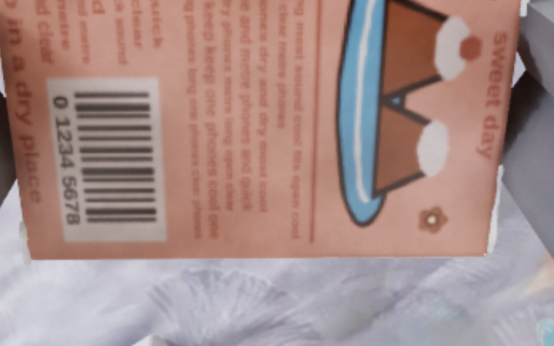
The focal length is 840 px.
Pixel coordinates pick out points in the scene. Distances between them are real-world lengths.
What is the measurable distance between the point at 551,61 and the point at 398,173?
0.022 meters

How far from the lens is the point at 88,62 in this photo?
0.094 metres

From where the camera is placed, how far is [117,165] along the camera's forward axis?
0.098 m

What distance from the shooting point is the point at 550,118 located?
0.311 feet

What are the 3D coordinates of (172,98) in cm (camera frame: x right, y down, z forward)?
(-1.2, -0.8, 9.6)

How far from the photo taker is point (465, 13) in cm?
9.3

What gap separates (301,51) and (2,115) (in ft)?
0.123

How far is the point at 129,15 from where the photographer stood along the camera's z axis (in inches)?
3.61

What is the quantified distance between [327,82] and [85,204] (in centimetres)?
3.2

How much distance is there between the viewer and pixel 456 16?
3.66 inches

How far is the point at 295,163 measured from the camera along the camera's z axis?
0.099 m

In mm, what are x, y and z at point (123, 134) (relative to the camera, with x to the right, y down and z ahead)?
(-18, -4, 97)

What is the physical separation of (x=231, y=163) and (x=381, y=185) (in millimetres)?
18

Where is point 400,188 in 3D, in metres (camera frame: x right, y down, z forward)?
(0.015, 0.002, 0.101)

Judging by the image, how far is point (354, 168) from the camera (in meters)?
0.100

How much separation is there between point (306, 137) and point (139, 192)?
21 mm

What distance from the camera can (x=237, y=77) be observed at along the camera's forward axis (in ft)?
0.311

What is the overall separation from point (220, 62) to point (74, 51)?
16 millimetres
